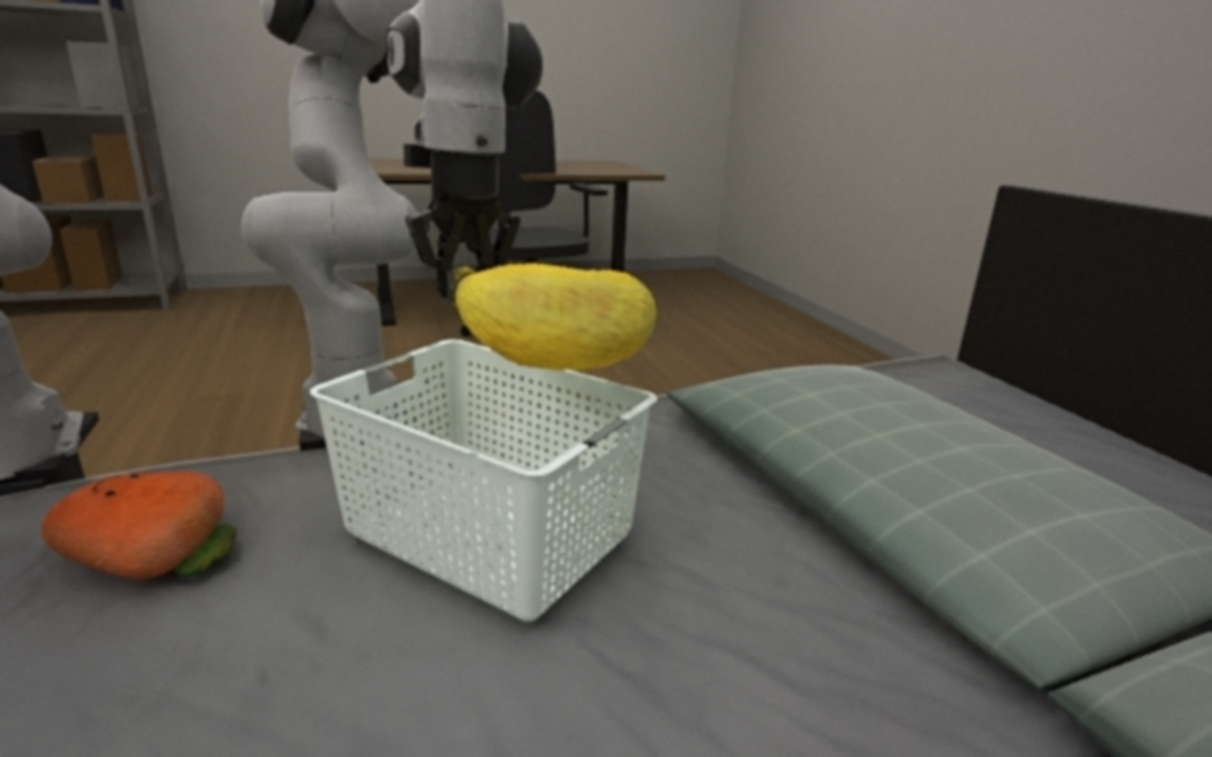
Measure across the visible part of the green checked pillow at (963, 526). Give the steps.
Actual size ≈ 71.5 cm
Edges: (694, 386), (1171, 635)
Apparent size = √((1171 - 694)² + (635 - 386)²) = 538 px
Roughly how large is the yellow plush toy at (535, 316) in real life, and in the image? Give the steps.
Actual size ≈ 22.2 cm
Edges: (457, 309), (654, 327)
Apparent size = √((654 - 457)² + (327 - 309)²) = 198 px
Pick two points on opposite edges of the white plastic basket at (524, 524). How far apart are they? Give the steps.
Actual size ≈ 38.9 cm
Edges: (325, 434), (632, 518)
Apparent size = √((632 - 325)² + (518 - 434)²) = 318 px
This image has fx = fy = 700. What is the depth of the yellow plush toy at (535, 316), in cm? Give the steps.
Depth = focal length · actual size / apparent size = 700 · 22.2 / 198 = 78.5 cm
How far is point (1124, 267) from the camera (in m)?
1.300
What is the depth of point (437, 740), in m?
0.638
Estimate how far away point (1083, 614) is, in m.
0.730
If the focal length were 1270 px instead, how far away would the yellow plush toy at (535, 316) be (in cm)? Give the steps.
Depth = focal length · actual size / apparent size = 1270 · 22.2 / 198 = 142.4 cm
